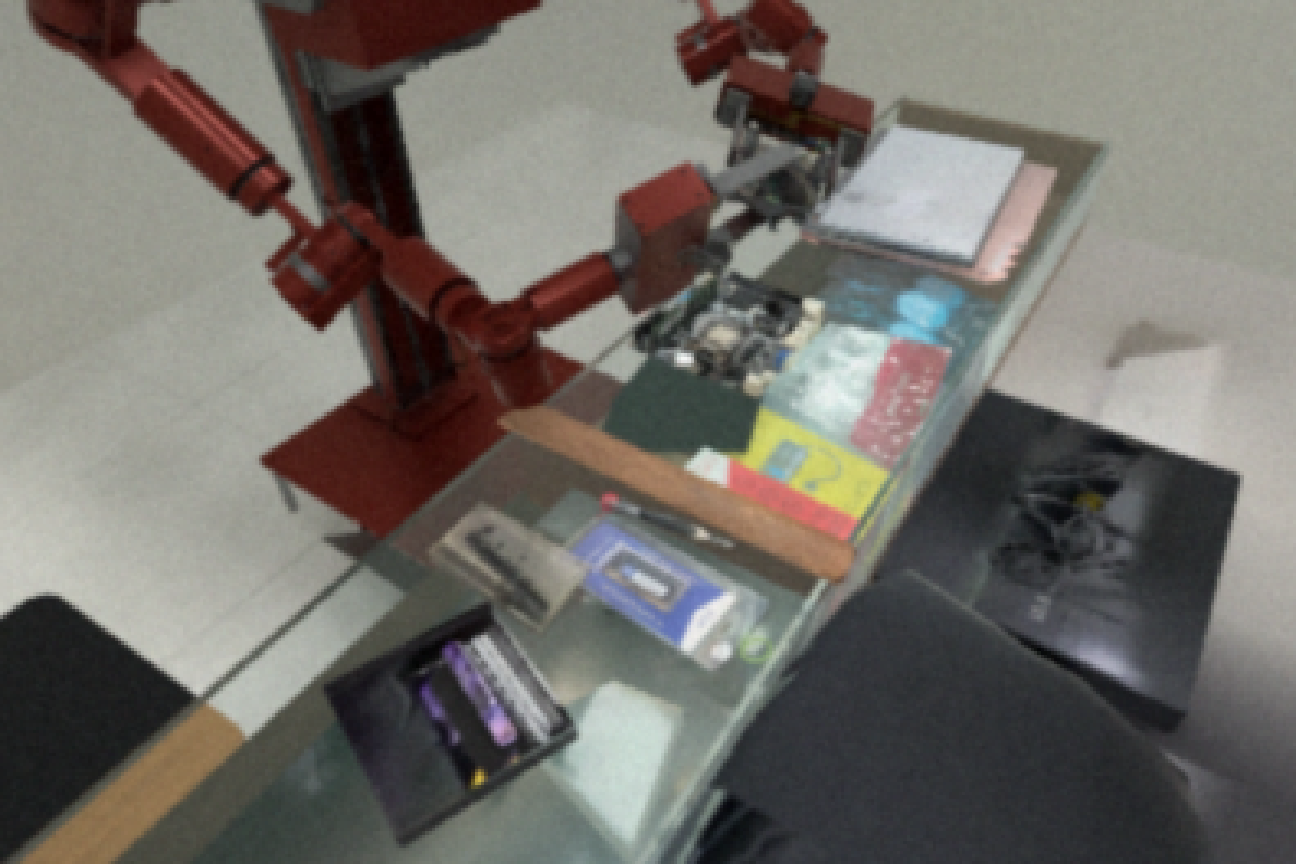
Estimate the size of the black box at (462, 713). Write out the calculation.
Actual size ≈ 13.7 cm
Opposite edges: (360, 767), (539, 674)
Apparent size = √((539 − 360)² + (767 − 674)²) = 202 px
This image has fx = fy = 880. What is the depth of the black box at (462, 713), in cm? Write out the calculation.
Distance from the camera = focal length × actual size / apparent size = 880 × 13.7 / 202 = 59.7 cm
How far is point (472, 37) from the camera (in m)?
1.122
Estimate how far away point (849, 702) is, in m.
0.672
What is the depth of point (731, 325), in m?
0.999
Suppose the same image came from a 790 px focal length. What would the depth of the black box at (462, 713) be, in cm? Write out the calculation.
Distance from the camera = focal length × actual size / apparent size = 790 × 13.7 / 202 = 53.6 cm
